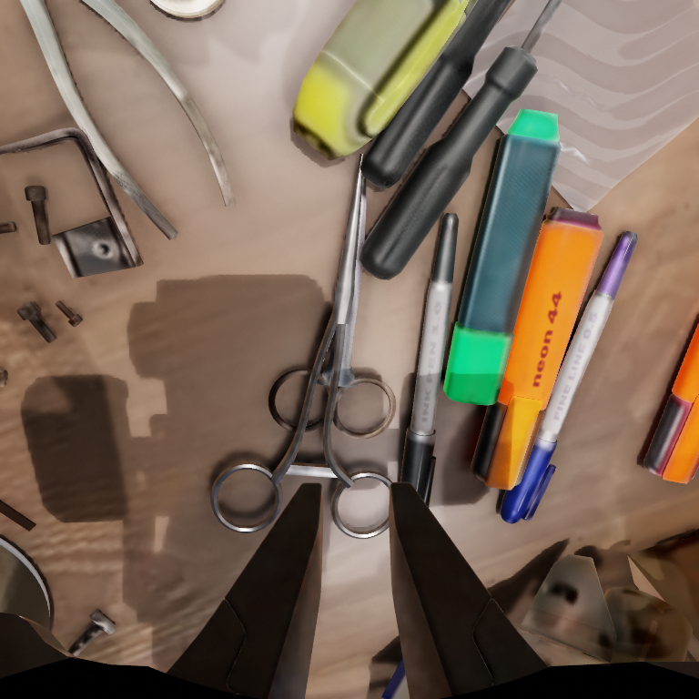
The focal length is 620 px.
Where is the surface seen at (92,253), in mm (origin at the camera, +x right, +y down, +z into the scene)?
(-96, -36, 234)

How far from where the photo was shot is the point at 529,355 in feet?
0.84

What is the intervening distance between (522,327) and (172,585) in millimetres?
201

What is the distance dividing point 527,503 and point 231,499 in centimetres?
13.5

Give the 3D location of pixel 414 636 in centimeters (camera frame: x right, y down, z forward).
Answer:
(1.0, 4.5, 9.9)

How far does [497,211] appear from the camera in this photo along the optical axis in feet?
0.77

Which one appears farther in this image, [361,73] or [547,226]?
[547,226]

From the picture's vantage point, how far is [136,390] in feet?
0.85

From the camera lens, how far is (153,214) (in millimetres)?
228

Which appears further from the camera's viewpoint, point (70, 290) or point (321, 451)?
point (321, 451)

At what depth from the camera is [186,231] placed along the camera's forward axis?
0.24 meters

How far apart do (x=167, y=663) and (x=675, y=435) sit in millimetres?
267

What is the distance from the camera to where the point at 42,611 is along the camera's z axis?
0.28 meters

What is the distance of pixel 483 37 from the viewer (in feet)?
0.70

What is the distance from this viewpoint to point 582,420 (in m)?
0.29

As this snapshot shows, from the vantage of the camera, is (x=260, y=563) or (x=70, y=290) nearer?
(x=260, y=563)

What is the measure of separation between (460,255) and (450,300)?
1.9 centimetres
